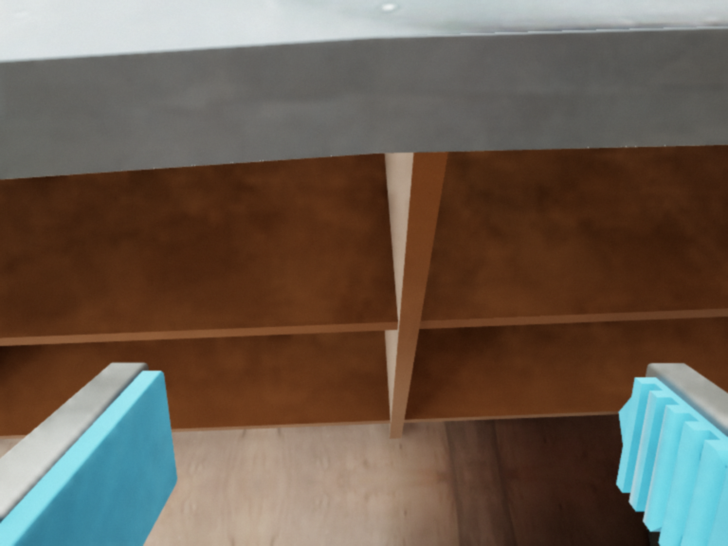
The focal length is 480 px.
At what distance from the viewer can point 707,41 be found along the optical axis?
98mm

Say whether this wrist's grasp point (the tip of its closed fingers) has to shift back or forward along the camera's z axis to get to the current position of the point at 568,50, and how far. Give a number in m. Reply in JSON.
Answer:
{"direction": "forward", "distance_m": 0.021}

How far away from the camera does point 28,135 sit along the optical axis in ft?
0.363

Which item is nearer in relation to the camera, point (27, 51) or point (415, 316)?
point (27, 51)

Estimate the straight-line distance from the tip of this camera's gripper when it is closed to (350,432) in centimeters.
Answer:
100.3

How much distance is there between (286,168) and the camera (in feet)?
2.421

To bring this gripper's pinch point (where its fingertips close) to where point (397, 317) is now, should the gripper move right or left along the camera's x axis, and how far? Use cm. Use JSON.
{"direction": "right", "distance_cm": 3.6}

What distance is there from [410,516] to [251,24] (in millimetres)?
999

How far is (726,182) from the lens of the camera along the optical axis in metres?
0.701

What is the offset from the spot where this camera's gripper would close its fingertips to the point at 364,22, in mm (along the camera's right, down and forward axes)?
(-5, -78, 20)

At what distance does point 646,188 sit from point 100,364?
107.2 cm

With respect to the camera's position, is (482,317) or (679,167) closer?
(482,317)

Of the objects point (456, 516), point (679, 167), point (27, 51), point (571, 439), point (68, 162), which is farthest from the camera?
point (571, 439)

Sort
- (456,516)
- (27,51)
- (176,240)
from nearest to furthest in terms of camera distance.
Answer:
(27,51)
(176,240)
(456,516)

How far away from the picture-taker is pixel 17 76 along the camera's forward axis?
0.098m

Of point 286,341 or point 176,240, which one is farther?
point 286,341

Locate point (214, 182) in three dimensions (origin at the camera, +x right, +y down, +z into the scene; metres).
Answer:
(-0.226, -0.137, 0.725)

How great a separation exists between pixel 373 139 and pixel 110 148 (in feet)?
0.209

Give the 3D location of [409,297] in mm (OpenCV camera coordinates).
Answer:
(49, 26, 519)

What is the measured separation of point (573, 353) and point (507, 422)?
204 millimetres

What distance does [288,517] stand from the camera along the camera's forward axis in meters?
0.943

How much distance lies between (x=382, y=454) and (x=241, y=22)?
100.4 centimetres

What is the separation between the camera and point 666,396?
6.9cm

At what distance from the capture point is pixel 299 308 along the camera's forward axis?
603mm

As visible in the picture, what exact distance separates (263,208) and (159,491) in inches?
25.34

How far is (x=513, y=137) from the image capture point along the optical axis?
0.119 meters

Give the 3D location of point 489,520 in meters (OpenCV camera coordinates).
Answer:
(0.244, 0.482, 0.932)
